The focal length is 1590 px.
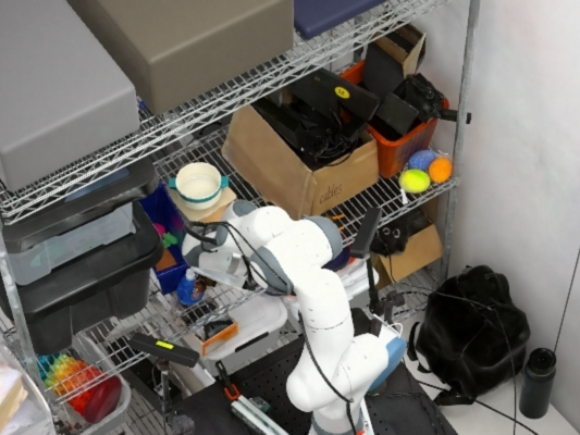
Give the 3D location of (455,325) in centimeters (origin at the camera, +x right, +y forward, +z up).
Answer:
(49.6, 477.2, -32.5)

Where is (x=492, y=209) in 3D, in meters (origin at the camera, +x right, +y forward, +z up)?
(0.588, 4.623, 0.024)

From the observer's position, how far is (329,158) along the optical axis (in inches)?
172.89

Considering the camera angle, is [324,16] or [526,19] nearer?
[324,16]

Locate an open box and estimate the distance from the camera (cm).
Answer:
(414,37), 443.7 cm

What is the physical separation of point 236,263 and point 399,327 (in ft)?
4.510

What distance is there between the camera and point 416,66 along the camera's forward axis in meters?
4.432

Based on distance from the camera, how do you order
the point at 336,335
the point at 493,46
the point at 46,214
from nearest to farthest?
the point at 336,335 < the point at 46,214 < the point at 493,46

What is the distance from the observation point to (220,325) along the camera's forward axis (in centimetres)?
469.0

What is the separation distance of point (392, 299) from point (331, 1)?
2.548 ft

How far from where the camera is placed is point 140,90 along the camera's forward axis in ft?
11.750

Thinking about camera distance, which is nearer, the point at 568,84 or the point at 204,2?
the point at 204,2

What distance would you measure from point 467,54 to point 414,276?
1.116 m

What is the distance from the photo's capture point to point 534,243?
177.55 inches

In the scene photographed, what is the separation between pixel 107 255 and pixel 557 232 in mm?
1243

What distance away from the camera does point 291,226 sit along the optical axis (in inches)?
139.42

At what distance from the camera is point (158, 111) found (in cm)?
357.5

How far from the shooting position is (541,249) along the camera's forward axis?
4.497 m
